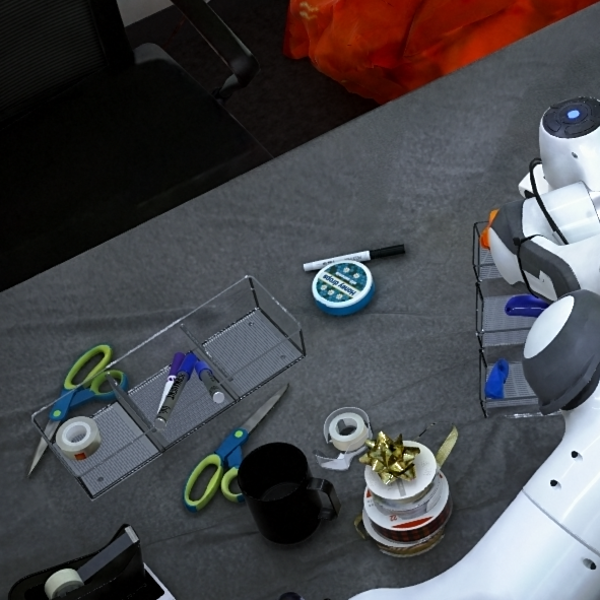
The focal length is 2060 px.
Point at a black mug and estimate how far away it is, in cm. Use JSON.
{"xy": [270, 497], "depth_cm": 239.7}
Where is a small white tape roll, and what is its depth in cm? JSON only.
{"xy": [341, 420], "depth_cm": 247.4}
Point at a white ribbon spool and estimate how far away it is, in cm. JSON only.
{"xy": [425, 482], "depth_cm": 230.4}
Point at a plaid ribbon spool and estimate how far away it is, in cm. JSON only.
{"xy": [396, 526], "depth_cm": 232.0}
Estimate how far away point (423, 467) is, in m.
2.320
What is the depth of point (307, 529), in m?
2.364
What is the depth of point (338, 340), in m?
2.590
